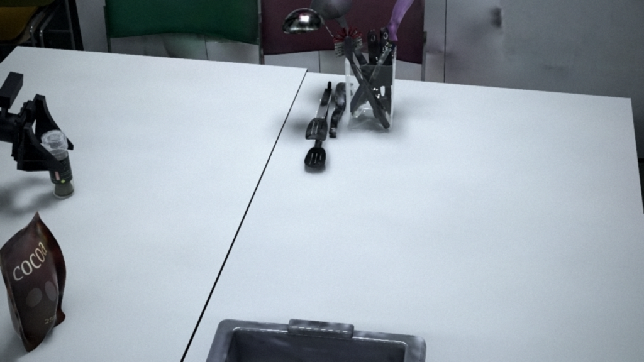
The brown pouch near <35, 286> and point <261, 205> sit about 0.50 m from each other.
In terms of distance to the camera, between the clear utensil container near <365, 99> and the brown pouch near <35, 286> the larger belongs to the clear utensil container.
In the real scene, the clear spice shaker near <61, 187> and the silver ladle near <297, 19> are separated by 0.58 m, point to point.
